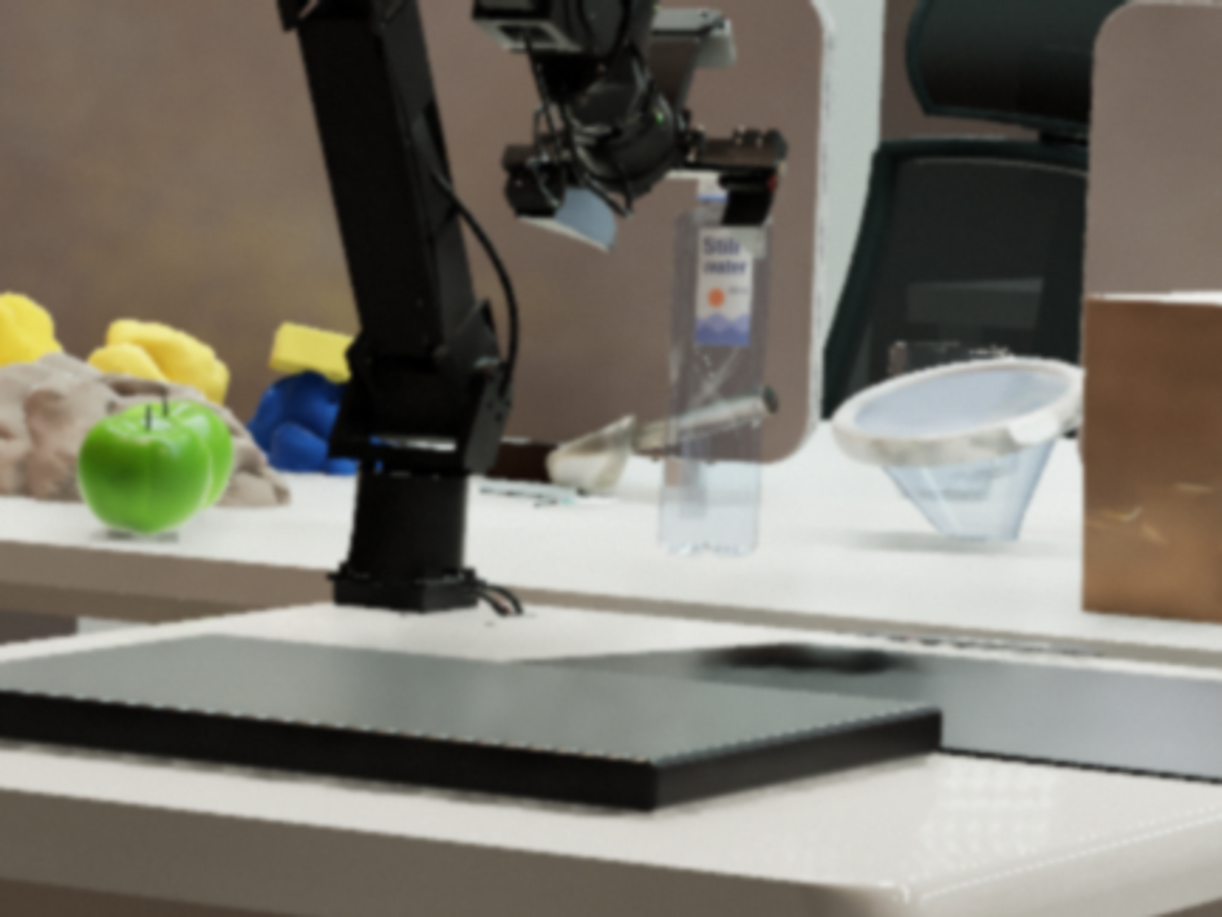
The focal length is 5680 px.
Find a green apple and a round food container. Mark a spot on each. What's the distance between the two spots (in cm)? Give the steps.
Green apple: pixel (145, 476), depth ≈ 334.6 cm
Round food container: pixel (920, 431), depth ≈ 349.2 cm
Difference in the image plane ≈ 46.9 cm
Depth difference = 349.2 - 334.6 = 14.6 cm
Total distance = √(difference in the image plane² + depth difference²) = √(46.9² + 14.6²) = 49.1 cm
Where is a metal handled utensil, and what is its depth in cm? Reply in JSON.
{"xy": [592, 471], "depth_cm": 378.7}
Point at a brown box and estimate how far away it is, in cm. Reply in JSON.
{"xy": [1217, 479], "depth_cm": 306.1}
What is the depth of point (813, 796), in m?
2.302
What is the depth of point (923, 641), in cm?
288.8
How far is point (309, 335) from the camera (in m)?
3.878
